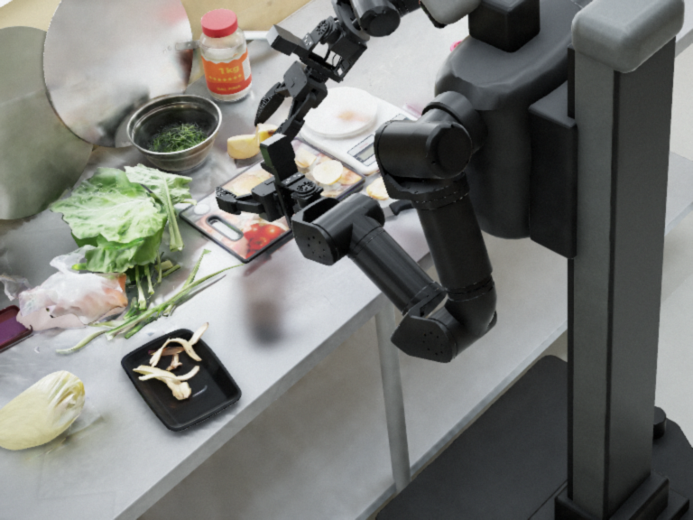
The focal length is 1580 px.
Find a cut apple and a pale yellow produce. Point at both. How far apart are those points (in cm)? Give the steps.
Cut apple: pixel (335, 171), depth ≈ 301.9 cm
Pale yellow produce: pixel (38, 402), depth ≈ 261.4 cm
Difference in the image plane ≈ 63.5 cm
Depth difference = 301.9 - 261.4 = 40.5 cm
Straight-line distance = √(difference in the image plane² + depth difference²) = √(63.5² + 40.5²) = 75.3 cm
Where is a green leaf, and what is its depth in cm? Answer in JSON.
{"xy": [179, 185], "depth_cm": 297.6}
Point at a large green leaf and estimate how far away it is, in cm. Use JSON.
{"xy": [86, 215], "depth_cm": 288.5}
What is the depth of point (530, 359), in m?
3.54
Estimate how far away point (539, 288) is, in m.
3.68
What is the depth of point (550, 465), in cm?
319.3
